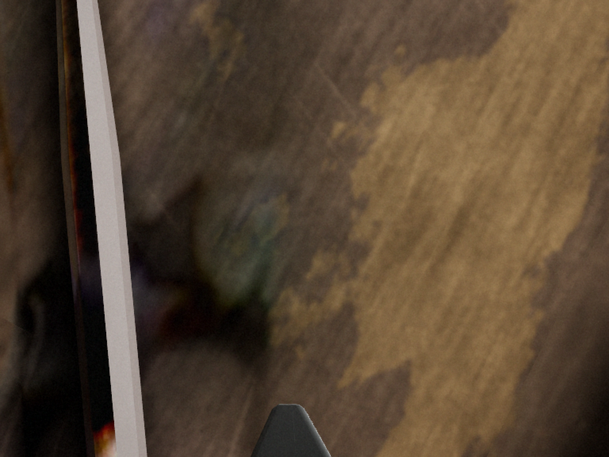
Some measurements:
which is nearer, point <259, 443> or the pointed metal bar seen at <101, 370>
point <259, 443>
the depth at point <70, 11> (inches)?
6.2 inches
How far does the camera sit from point <72, 86> (inches)?
6.2 inches
I want to know how far point <109, 273> is from the camera. (Unit: inches)
6.1 inches
what depth is point <74, 108> at
(Unit: inches)
6.1 inches
From where this photo was taken, how far away is point <93, 179> (inches)?
6.1 inches
Estimate the camera's range to point <90, 385>. (Unit: inches)
6.0 inches
